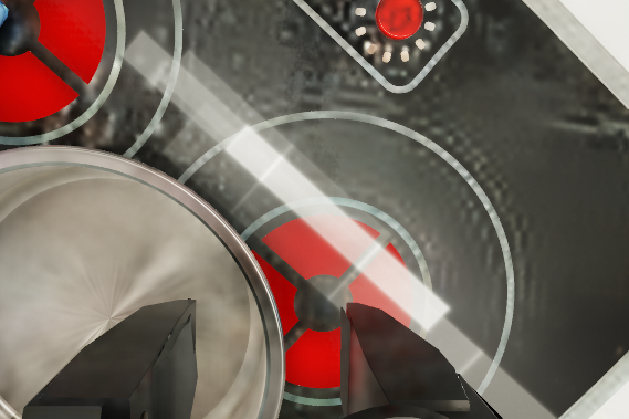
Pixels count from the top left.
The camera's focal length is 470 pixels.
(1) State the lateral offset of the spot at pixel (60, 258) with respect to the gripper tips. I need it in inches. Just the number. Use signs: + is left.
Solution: 2.3
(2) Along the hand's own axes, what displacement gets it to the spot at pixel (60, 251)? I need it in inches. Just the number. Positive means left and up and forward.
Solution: (2.3, 0.8, 0.8)
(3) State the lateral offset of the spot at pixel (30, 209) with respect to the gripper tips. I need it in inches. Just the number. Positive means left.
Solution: 2.5
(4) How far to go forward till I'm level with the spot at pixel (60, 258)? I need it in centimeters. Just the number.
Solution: 2.0
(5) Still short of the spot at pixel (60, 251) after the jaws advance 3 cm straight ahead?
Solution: no
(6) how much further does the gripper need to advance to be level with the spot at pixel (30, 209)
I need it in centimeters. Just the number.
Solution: 1.9
